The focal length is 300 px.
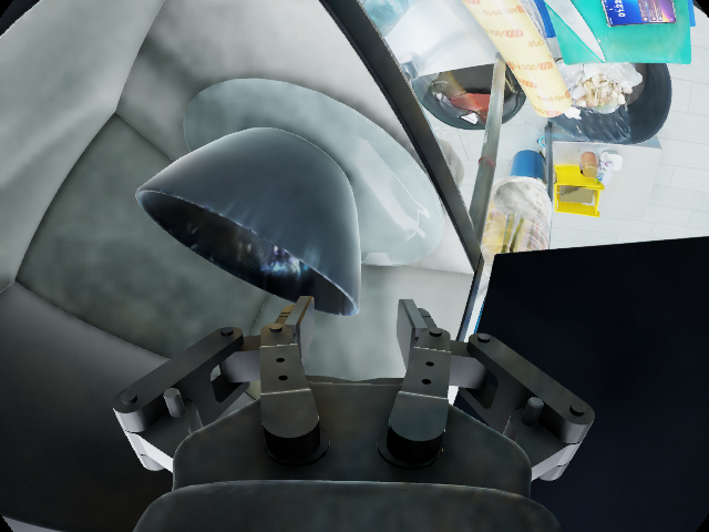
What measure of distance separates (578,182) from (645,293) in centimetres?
157.3

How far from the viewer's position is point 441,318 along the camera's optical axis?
0.861 ft

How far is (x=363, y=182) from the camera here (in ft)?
0.645

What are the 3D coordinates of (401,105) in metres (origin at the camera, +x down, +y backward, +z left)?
(-0.083, -0.138, -0.024)

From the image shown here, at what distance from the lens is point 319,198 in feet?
0.480

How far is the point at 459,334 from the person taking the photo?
0.814ft

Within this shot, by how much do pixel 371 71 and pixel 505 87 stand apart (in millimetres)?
1199

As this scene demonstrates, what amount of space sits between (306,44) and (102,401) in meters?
0.224

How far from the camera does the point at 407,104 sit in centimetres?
14.2

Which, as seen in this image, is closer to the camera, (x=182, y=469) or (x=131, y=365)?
(x=182, y=469)

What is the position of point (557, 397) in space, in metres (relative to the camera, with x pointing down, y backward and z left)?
(0.038, -0.066, -0.059)

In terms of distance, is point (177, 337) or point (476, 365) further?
point (177, 337)

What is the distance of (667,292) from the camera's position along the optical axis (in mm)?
121

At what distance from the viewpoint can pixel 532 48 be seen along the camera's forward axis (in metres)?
0.392

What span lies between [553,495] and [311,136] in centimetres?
27.9

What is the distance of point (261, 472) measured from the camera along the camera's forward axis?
0.158 feet

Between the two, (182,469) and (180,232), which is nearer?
(182,469)
